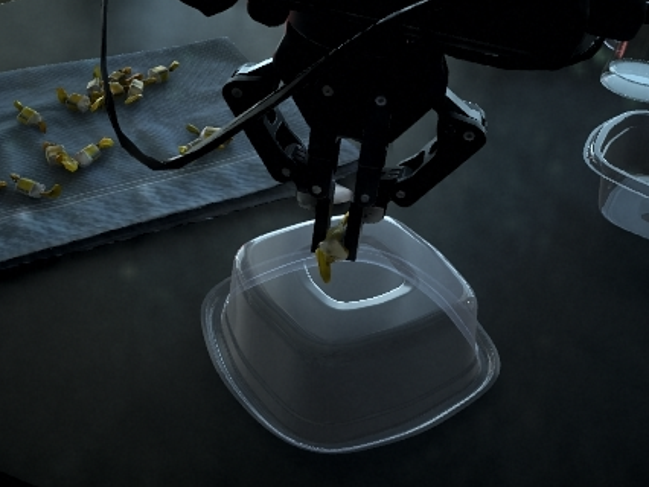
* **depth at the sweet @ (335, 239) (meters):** 0.384
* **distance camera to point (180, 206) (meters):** 0.577
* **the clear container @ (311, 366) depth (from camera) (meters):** 0.387
